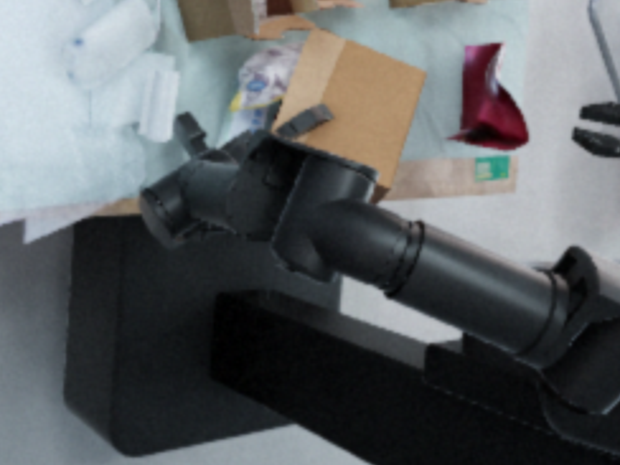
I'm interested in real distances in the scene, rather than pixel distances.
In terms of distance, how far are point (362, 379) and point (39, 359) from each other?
0.77m

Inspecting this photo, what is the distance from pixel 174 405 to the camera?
158.2 cm

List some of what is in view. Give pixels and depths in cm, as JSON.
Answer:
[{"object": "packet", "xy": [481, 67], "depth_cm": 162.4}]

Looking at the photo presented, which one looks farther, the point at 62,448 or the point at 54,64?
the point at 62,448

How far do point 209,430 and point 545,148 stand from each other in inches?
67.65

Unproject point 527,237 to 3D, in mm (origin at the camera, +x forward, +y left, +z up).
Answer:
(2875, -729, -12)

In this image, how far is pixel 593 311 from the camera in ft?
2.58

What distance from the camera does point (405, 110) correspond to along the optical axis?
1242 millimetres

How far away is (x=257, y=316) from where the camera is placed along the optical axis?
151.0 centimetres

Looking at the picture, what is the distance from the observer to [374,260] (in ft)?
2.55

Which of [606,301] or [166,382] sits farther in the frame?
[166,382]

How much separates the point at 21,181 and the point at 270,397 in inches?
25.56

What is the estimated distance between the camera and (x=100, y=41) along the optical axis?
1081 mm

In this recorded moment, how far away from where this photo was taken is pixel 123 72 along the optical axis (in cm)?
113.7

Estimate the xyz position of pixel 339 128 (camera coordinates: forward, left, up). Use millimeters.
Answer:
(1204, -42, 156)

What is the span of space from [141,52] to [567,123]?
7.000 ft

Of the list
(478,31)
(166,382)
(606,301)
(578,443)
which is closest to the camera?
(606,301)

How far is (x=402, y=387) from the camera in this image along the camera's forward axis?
1.26 metres
